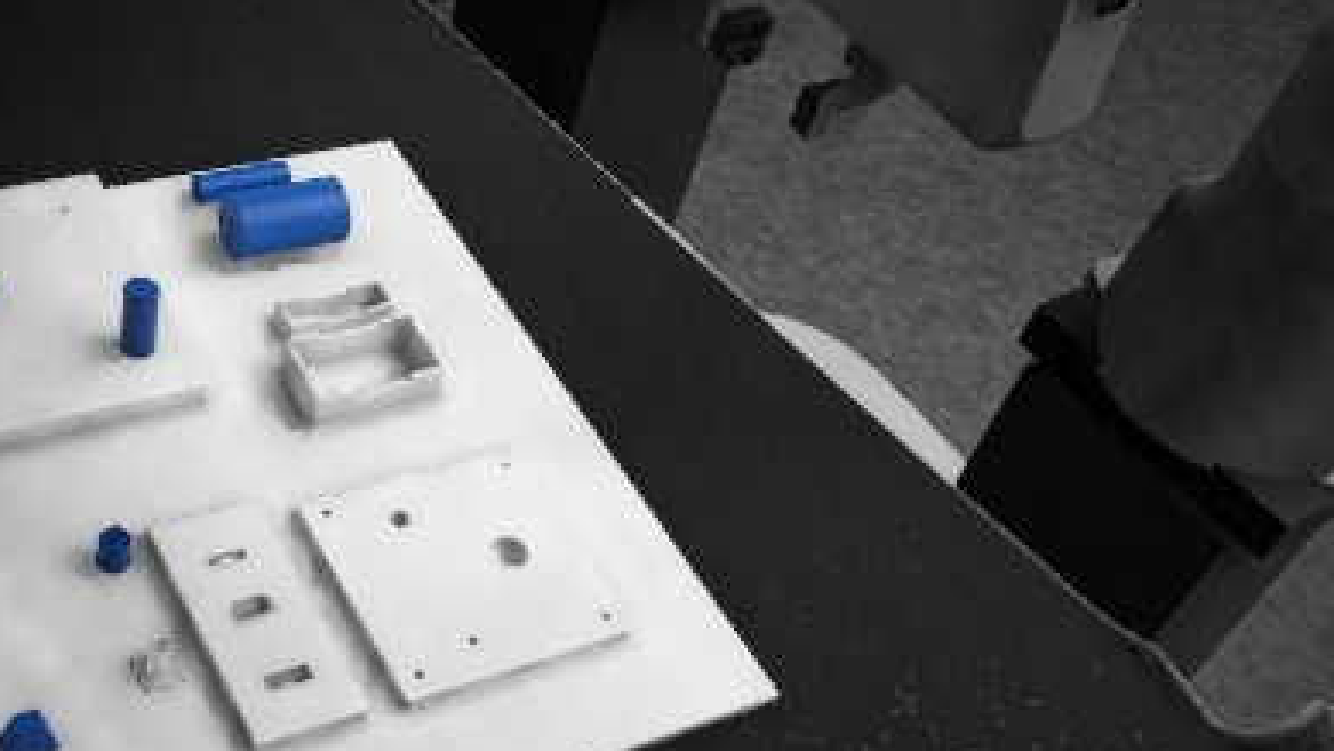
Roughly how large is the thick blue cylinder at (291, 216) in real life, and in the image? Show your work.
Actual span: about 6.4 cm
Endpoints: (220, 229), (349, 207)
Span in pixels = sqrt((349 - 220)^2 + (229 - 207)^2) = 131 px
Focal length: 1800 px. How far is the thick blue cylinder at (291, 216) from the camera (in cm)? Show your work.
Distance = focal length * actual span / span in pixels = 1800 * 6.4 / 131 = 87.9 cm
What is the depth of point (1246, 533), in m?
0.893
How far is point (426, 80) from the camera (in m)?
1.019
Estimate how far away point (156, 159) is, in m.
0.931
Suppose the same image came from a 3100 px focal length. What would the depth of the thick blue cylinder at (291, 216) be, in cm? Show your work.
Distance = focal length * actual span / span in pixels = 3100 * 6.4 / 131 = 151.5 cm
